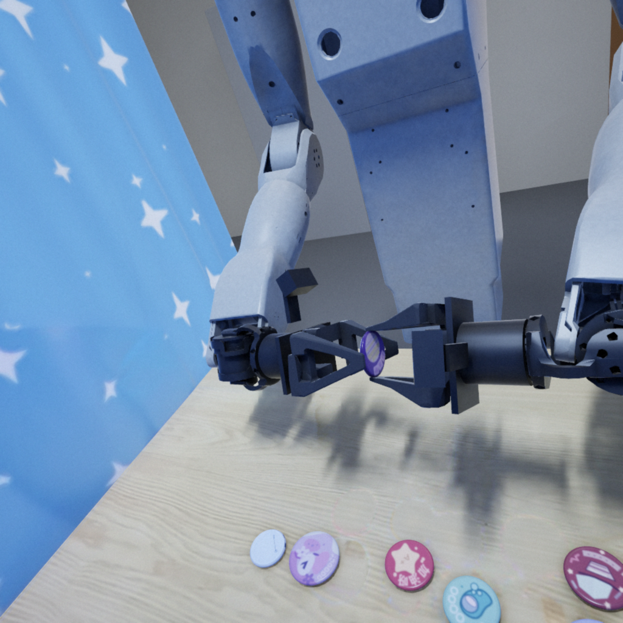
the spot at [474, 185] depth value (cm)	57.9
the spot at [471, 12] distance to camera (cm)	47.2
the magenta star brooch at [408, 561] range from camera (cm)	42.6
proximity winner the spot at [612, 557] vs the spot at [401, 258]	spot at [612, 557]
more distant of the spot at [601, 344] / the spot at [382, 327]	spot at [382, 327]
